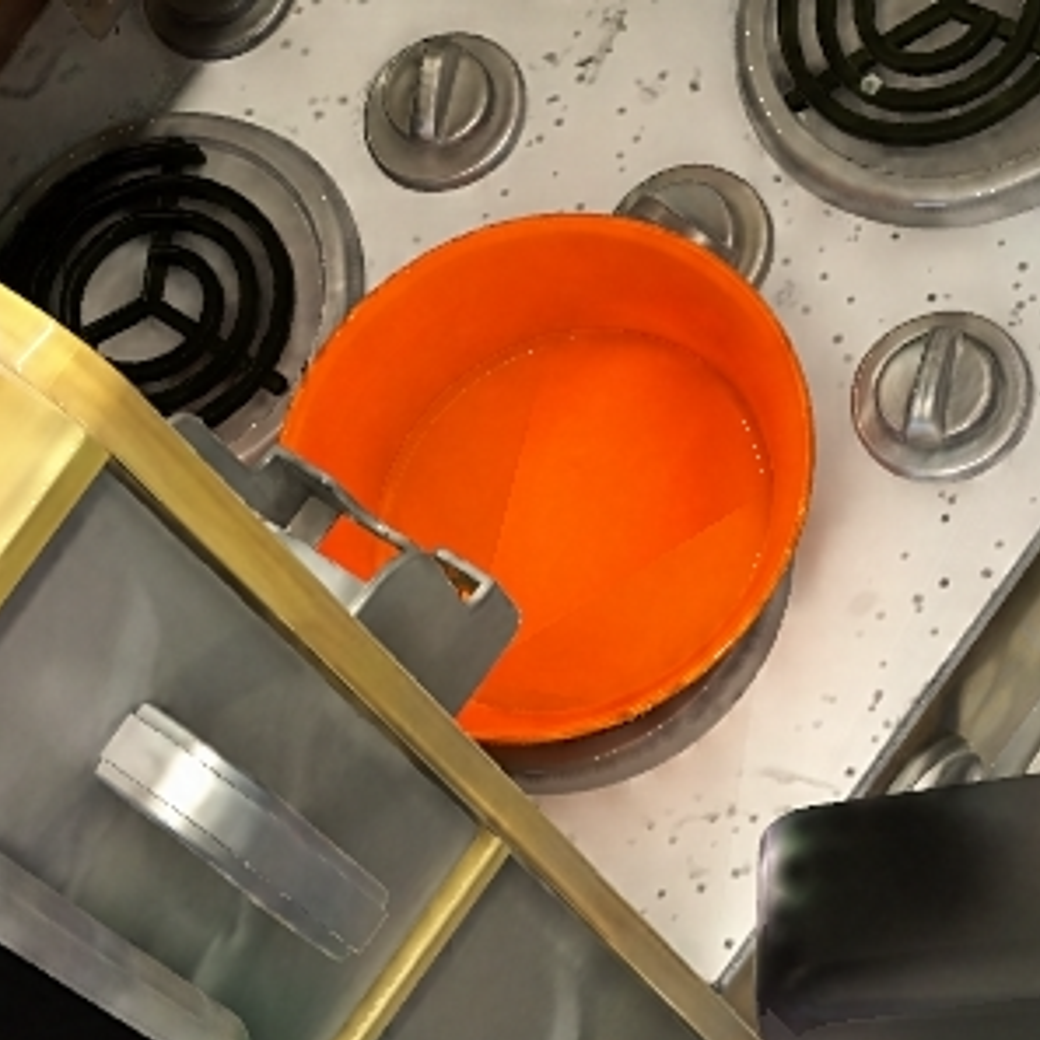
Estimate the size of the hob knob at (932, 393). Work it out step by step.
True size ≈ 3.5 cm
Opposite edges: (893, 433), (980, 347)
Size in the image = sqrt((980 - 893)^2 + (433 - 347)^2) = 122 px
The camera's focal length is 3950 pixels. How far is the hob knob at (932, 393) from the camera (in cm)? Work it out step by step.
Depth = focal length * true size / size in the image = 3950 * 3.5 / 122 = 113.3 cm
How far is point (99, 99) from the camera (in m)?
1.269
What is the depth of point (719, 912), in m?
1.122
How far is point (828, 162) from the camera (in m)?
1.165
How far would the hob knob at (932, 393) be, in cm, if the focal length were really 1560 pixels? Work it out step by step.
Depth = focal length * true size / size in the image = 1560 * 3.5 / 122 = 44.8 cm
